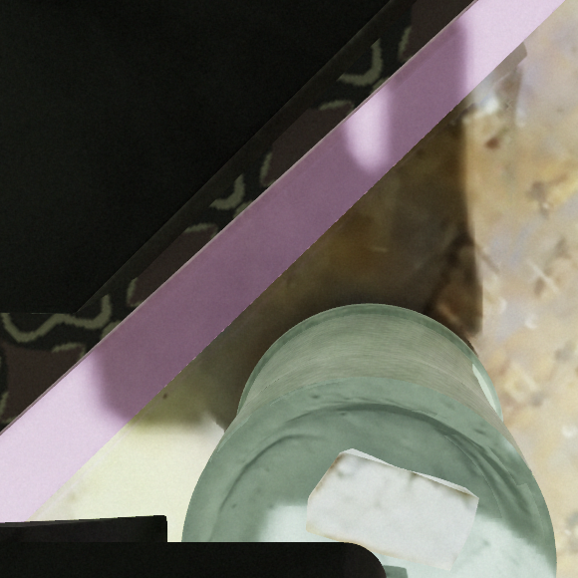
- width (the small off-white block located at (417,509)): 17 mm
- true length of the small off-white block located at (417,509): 33 mm
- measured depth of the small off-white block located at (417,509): 166 mm
